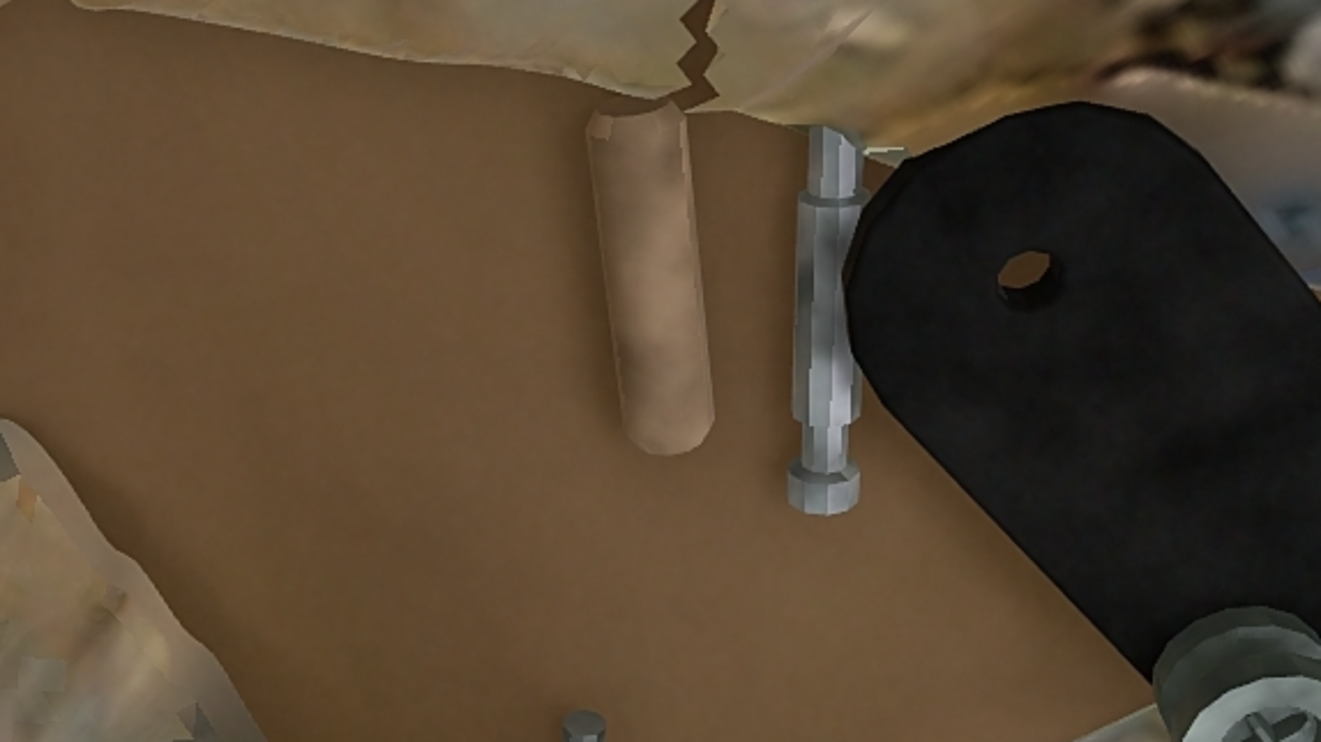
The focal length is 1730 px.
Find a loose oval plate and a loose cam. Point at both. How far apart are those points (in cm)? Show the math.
Loose oval plate: pixel (1158, 478), depth ≈ 14.3 cm
Loose cam: pixel (1262, 733), depth ≈ 14.3 cm
Offset across the image ≈ 2.3 cm
Depth offset = 14.3 - 14.3 = 0.0 cm
Total distance = √(offset across the image² + depth offset²) = √(2.3² + 0.0²) = 2.3 cm
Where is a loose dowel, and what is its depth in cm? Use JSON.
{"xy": [651, 240], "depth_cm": 13.9}
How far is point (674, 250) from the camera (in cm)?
13.9
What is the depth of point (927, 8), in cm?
12.5
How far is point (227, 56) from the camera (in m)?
0.142
